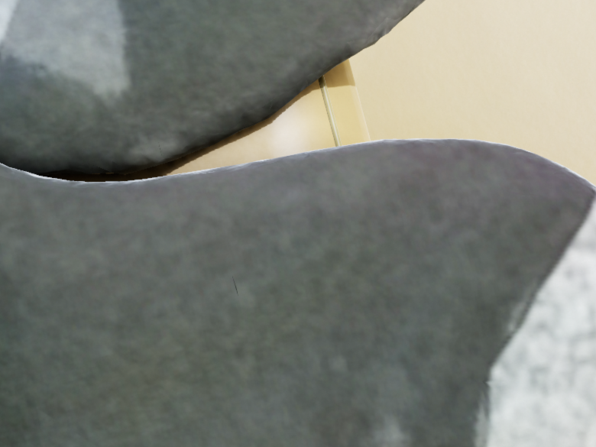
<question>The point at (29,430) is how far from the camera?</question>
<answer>0.350 meters</answer>
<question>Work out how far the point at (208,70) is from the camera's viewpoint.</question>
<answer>0.377 meters</answer>
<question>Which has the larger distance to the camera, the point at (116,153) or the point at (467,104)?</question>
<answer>The point at (467,104)</answer>
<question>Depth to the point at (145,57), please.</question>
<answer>0.376 meters</answer>
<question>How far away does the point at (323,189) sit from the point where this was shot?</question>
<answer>0.360 meters</answer>
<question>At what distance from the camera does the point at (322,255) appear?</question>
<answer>0.355 meters</answer>
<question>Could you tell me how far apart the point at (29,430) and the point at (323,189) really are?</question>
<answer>0.055 meters</answer>
